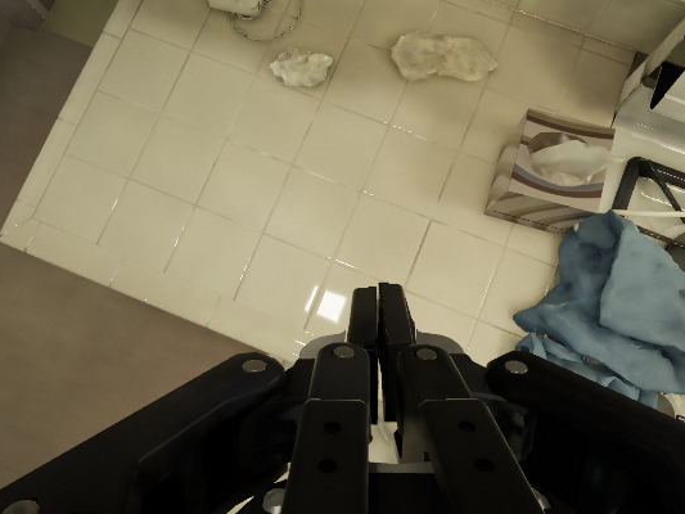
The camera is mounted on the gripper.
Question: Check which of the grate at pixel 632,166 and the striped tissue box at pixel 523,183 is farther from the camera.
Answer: the grate

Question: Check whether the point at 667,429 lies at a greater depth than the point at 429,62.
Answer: no

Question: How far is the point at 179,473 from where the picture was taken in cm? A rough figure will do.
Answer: ~10cm

